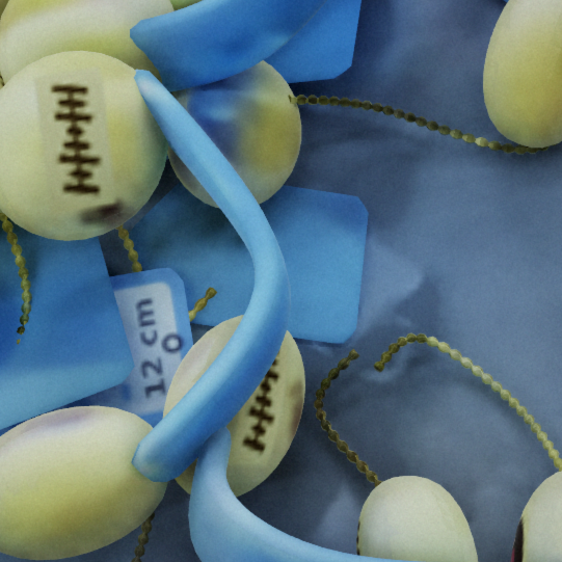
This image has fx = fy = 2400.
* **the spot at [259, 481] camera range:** 0.564 m
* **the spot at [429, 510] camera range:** 0.540 m
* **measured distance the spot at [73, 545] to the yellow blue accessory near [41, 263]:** 0.088 m
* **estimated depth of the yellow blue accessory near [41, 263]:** 0.603 m
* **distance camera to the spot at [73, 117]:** 0.564 m
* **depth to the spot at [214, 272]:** 0.608 m
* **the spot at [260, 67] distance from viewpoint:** 0.608 m
